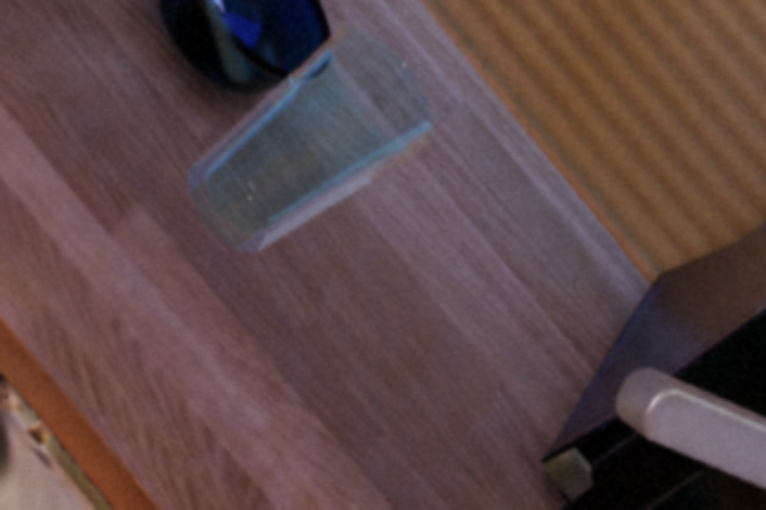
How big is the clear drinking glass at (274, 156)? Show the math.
True size ≈ 15.0 cm
Endpoints: (194, 208), (409, 70)
Size in pixels = sqrt((409 - 194)^2 + (208 - 70)^2) = 255 px
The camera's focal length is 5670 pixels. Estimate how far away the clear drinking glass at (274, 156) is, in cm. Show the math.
Distance = focal length * true size / size in pixels = 5670 * 15.0 / 255 = 333.5 cm
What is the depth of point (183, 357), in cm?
322.8
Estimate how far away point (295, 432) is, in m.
3.268
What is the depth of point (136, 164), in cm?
331.0
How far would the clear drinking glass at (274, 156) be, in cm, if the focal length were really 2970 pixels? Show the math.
Distance = focal length * true size / size in pixels = 2970 * 15.0 / 255 = 174.7 cm
